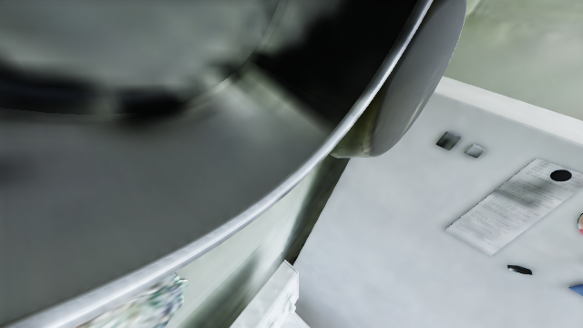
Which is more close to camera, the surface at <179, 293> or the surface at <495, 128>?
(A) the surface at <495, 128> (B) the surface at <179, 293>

B

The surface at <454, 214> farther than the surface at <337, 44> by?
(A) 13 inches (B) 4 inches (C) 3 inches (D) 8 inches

A

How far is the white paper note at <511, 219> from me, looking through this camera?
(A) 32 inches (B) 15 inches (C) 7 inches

B

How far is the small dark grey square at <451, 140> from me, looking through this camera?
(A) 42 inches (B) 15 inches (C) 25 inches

B

